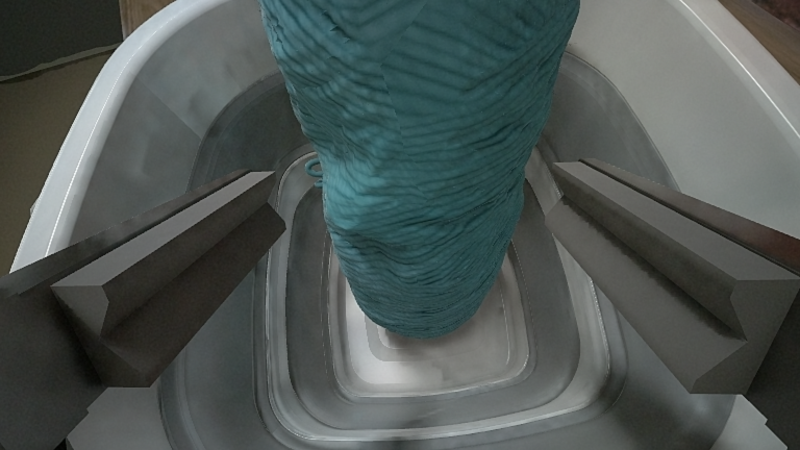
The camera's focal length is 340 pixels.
- In the left-right direction, how far is point x=179, y=27 from the fingers, in cm? Round it.
- left 10 cm
- What is the remaining forward travel for the fingers to reach point x=179, y=27, in cm? Round it.
- approx. 4 cm
- What's the straight-line gap from fingertip to point x=340, y=399, in cm? Round it.
- approx. 17 cm
- For the tool to point directly at point x=179, y=27, does it move up or down in the camera picture?
- up
- Is point x=313, y=333 leftward or rightward of the gripper?
- left
